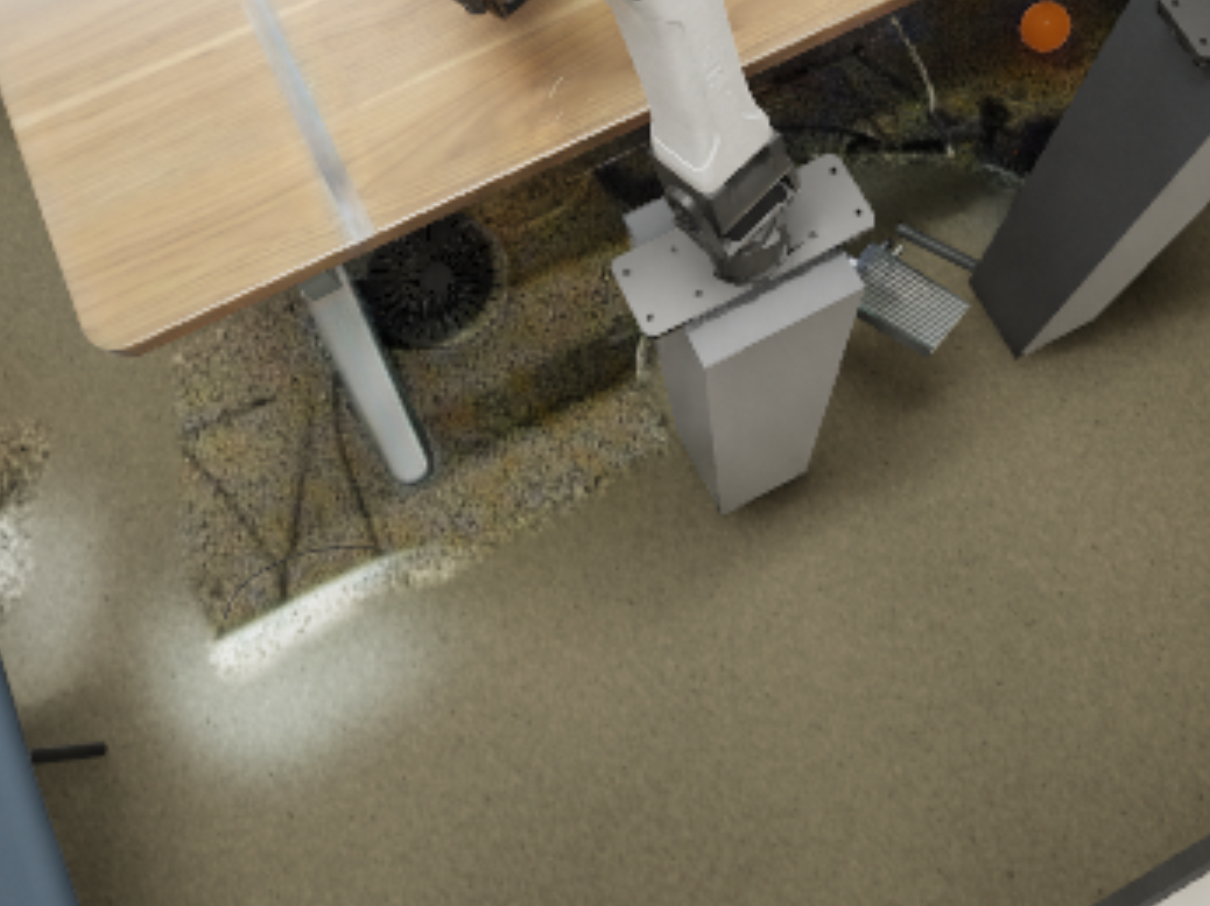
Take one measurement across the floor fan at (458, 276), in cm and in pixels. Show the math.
Physical size ≈ 21.6 cm
Endpoints: (374, 315), (505, 255)
Size in pixels = √((505 − 374)² + (315 − 255)²) = 144 px
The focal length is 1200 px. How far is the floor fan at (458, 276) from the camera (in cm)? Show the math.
Distance from the camera = focal length × physical size / size in pixels = 1200 × 21.6 / 144 = 180.0 cm
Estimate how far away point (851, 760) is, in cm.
163.8
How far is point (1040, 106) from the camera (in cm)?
192.2
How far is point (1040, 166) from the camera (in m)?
1.408
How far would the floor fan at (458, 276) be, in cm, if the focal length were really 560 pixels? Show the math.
Distance from the camera = focal length × physical size / size in pixels = 560 × 21.6 / 144 = 84.0 cm
